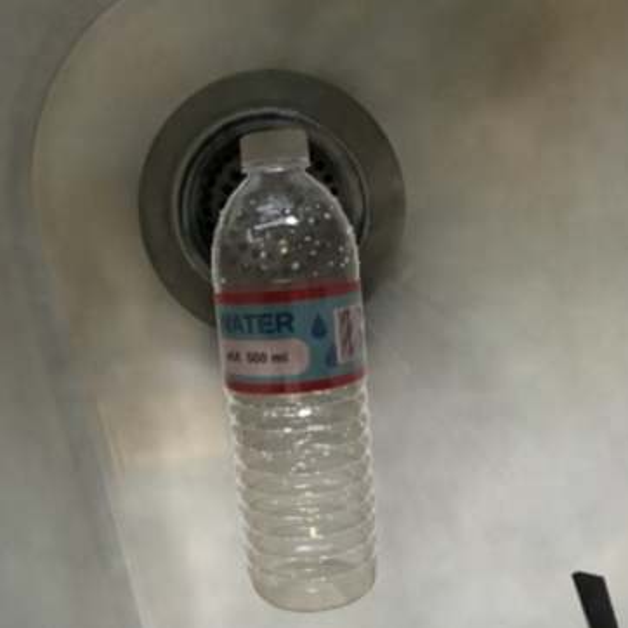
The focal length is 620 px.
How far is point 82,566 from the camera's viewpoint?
0.27 metres

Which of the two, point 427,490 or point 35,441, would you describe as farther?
point 427,490

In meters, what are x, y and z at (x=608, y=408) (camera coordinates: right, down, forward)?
(0.140, 0.046, 0.302)

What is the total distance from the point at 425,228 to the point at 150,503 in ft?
0.62

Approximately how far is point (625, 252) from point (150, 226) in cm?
21.5

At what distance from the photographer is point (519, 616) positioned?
32.0cm

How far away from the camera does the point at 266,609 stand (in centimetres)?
31.7

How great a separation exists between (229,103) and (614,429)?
0.24 metres

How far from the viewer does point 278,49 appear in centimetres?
27.2

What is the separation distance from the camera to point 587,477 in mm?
308

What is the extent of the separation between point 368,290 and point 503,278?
0.06 m

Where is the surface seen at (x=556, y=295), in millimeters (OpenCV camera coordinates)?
(111, -8, 293)

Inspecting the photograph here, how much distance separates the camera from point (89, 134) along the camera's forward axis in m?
0.27

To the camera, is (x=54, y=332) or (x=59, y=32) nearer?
(x=59, y=32)

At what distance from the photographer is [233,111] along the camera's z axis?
10.90 inches

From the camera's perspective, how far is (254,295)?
0.24 meters

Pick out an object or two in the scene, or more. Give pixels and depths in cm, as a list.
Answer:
- clear plastic bottle [318, 420]: 24.3 cm
